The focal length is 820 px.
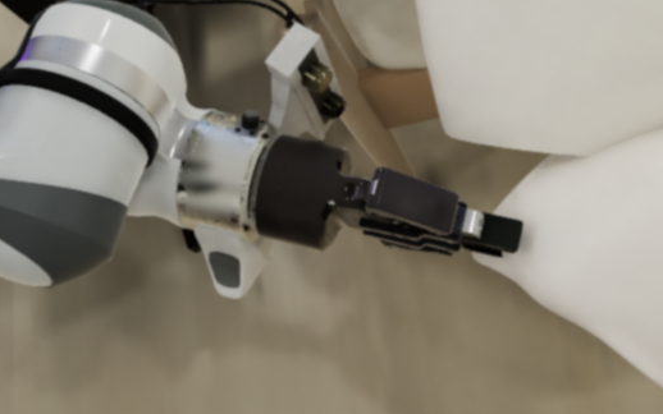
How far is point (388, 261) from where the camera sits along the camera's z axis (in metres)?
1.29

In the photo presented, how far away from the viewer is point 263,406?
1.28 m

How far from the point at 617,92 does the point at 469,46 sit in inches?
4.20

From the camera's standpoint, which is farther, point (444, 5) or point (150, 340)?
point (150, 340)

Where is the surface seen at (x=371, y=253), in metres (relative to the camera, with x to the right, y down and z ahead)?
(0.064, 0.074, 1.302)

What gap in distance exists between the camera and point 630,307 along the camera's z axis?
0.50 metres

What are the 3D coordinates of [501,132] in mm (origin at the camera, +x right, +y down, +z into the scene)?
(117, -52, 558)

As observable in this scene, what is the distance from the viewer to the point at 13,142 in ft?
1.50

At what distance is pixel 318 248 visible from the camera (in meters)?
0.57

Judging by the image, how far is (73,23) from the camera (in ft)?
1.62

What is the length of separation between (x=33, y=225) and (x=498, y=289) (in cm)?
88.0

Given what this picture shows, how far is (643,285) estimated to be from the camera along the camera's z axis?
0.49 meters

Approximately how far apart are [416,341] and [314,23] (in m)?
0.58

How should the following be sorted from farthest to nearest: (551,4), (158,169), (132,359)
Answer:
1. (132,359)
2. (158,169)
3. (551,4)

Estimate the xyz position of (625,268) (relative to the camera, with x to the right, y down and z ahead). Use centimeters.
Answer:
(18.1, 3.8, 49.6)

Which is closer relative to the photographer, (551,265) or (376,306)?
(551,265)

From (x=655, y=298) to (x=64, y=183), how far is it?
13.81 inches

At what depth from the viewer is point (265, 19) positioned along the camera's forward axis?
4.966ft

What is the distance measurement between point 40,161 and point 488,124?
11.34 inches

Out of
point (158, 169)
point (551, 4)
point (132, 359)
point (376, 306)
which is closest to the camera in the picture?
point (551, 4)

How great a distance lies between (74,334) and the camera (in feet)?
4.68

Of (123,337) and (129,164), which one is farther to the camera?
(123,337)

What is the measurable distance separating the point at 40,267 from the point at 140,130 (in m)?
0.10
